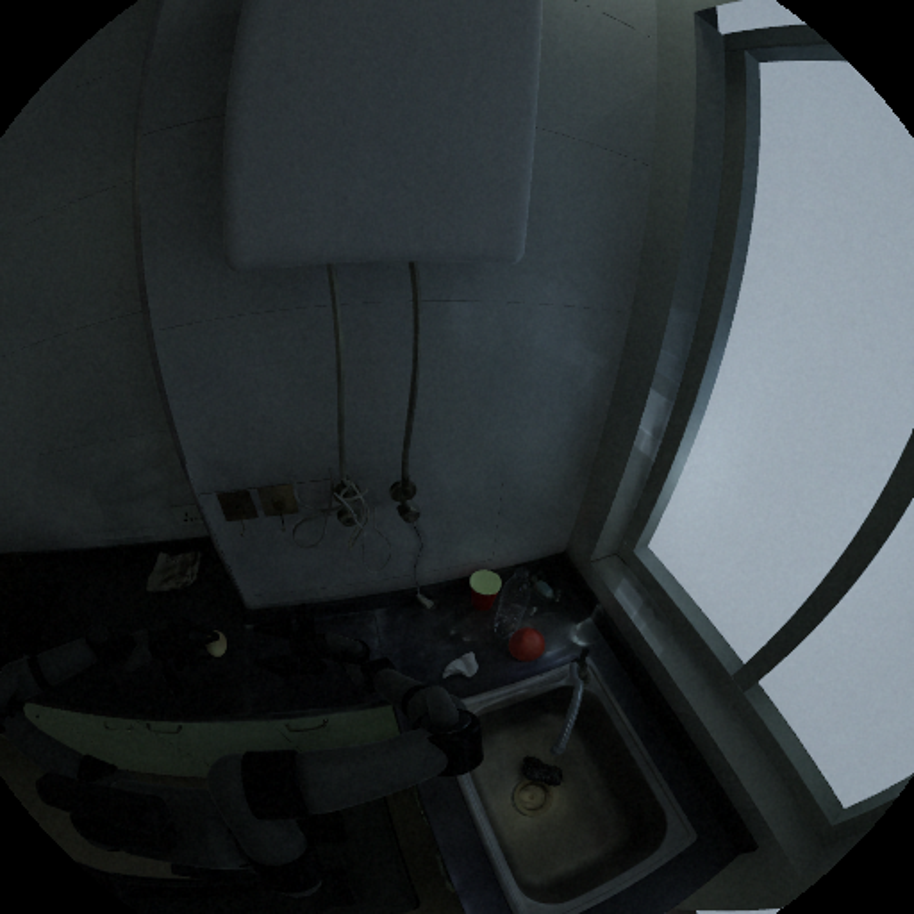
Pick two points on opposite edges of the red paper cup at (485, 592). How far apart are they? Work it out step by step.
Real span ~ 10.0 cm
Edges: (485, 569), (485, 610)
Span in the image = 610 - 569 = 41 px
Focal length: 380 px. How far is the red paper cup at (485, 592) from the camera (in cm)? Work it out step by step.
Distance = focal length * real span / span in the image = 380 * 10.0 / 41 = 92.7 cm
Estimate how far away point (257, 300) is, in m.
0.46
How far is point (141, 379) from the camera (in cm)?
67.3
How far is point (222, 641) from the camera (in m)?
0.57
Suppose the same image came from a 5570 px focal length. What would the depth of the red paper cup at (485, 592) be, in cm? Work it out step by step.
Distance = focal length * real span / span in the image = 5570 * 10.0 / 41 = 1358.5 cm
